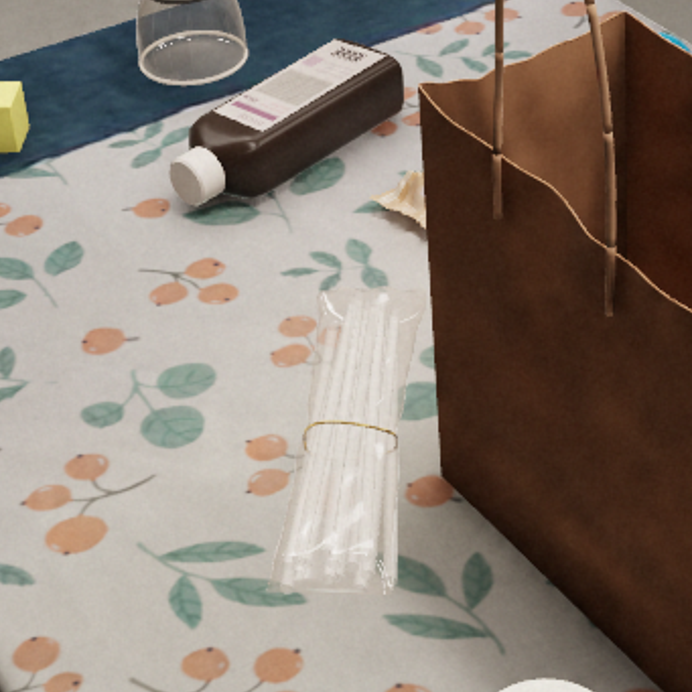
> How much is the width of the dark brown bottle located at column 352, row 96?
2.5 inches
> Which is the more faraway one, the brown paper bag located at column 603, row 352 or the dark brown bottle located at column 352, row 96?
the dark brown bottle
